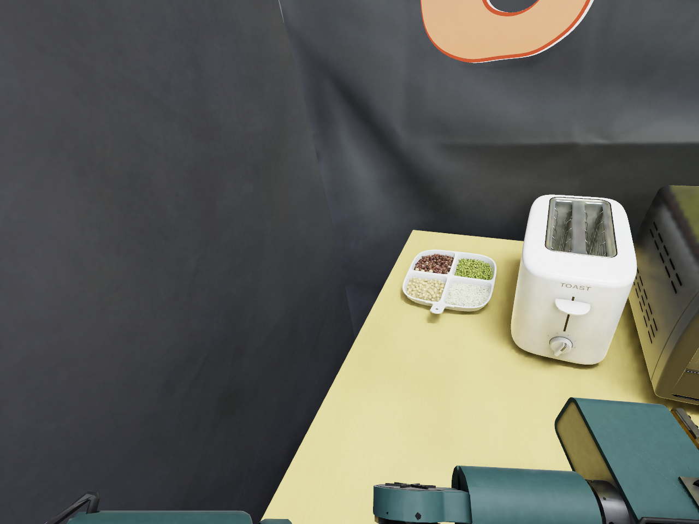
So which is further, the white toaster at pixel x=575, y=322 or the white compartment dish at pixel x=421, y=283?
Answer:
the white compartment dish
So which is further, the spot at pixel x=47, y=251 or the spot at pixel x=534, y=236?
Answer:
the spot at pixel x=534, y=236
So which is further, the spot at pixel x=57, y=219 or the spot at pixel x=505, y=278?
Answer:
the spot at pixel x=505, y=278
